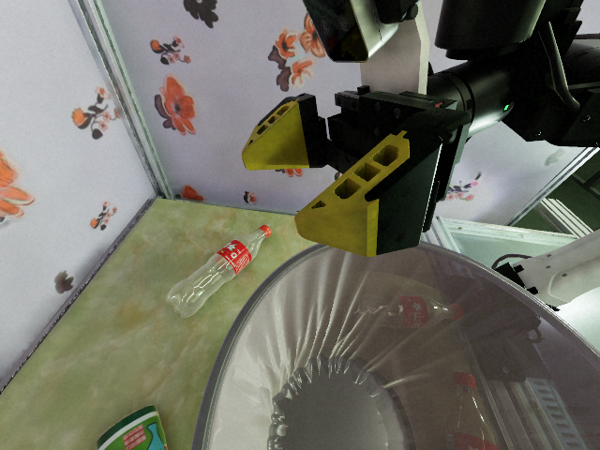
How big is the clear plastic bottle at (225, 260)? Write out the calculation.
Actual span ~ 22.8 cm
Endpoints: (174, 308), (262, 227)
Span in pixels = sqrt((262 - 174)**2 + (308 - 227)**2) = 120 px
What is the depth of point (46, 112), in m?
0.352
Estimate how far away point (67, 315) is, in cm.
39.2
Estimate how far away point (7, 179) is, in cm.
31.4
